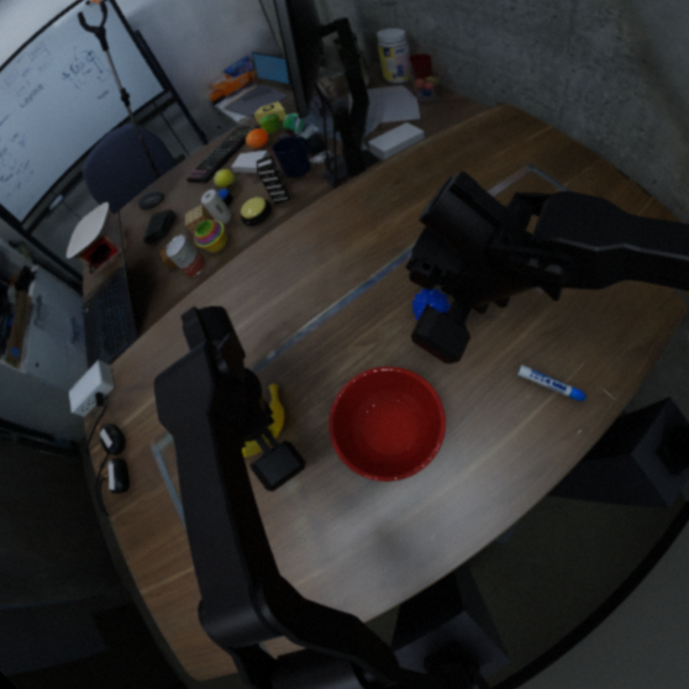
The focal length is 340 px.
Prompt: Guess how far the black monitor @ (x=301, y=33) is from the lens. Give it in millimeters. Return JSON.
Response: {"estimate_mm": 598}

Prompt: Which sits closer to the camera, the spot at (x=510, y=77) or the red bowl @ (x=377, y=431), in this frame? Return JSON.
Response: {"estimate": "red bowl @ (x=377, y=431)"}

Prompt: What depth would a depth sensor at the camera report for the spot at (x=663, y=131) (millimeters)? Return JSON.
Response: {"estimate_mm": 388}

